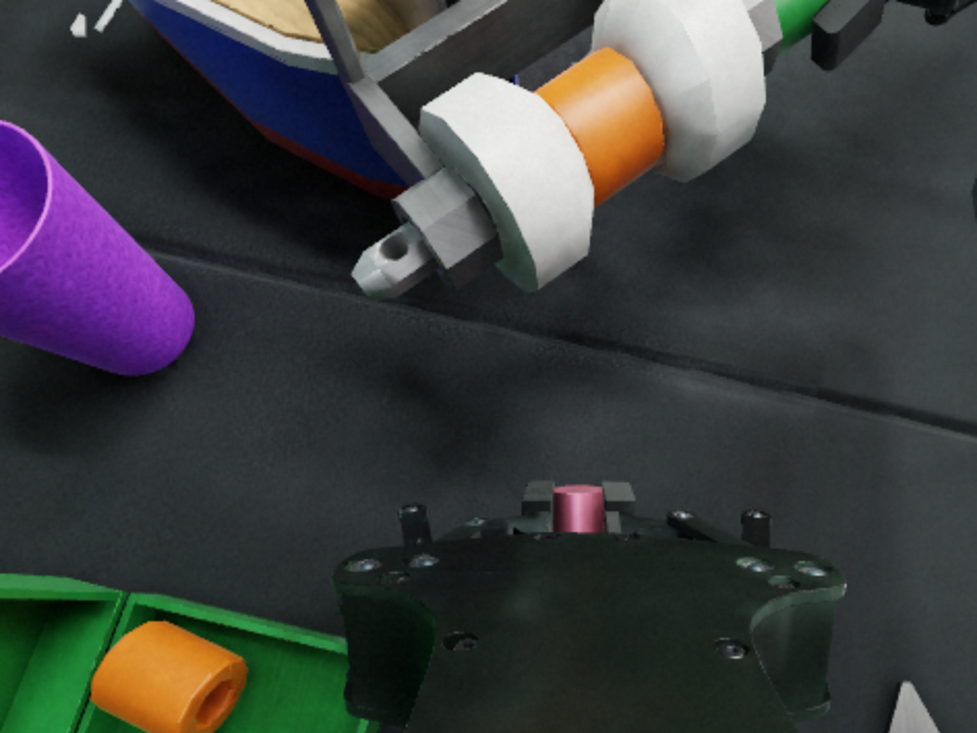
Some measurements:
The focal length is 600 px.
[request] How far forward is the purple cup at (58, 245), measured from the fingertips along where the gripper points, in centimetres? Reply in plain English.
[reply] The forward distance from the fingertips along the tool axis to the purple cup at (58, 245) is 2.2 cm.
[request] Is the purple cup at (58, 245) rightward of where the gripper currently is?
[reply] No.
